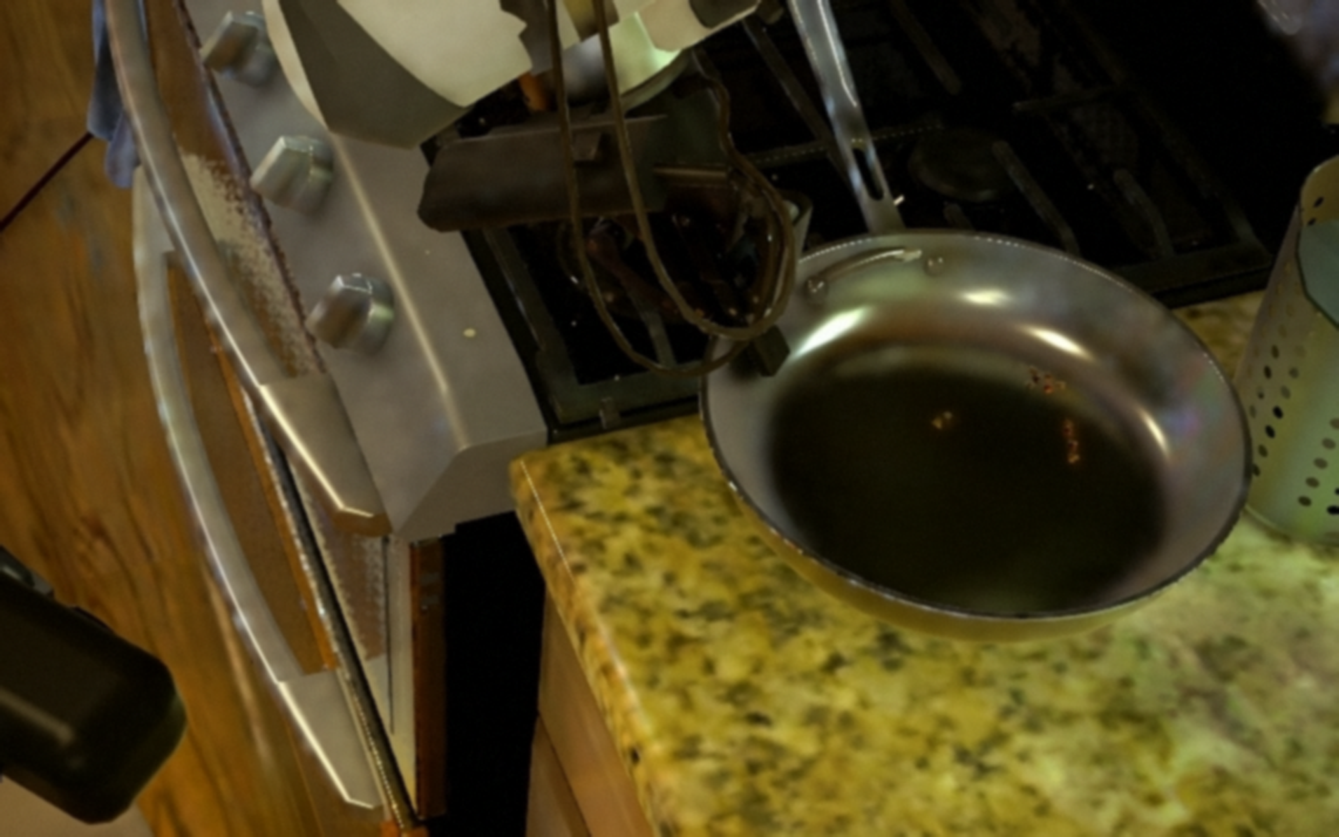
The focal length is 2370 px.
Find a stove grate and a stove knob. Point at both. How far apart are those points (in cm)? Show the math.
Stove grate: pixel (1148, 272), depth ~ 140.2 cm
Stove knob: pixel (290, 178), depth ~ 141.6 cm
Gap across the image ~ 51.4 cm
Depth gap = 141.6 - 140.2 = 1.4 cm
Total distance = sqrt(gap across the image**2 + depth gap**2) = sqrt(51.4**2 + 1.4**2) = 51.4 cm
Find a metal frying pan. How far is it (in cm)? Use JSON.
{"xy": [945, 375], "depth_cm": 122.4}
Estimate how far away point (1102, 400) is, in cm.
121.9
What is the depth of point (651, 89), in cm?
108.5
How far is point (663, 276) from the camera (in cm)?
94.3
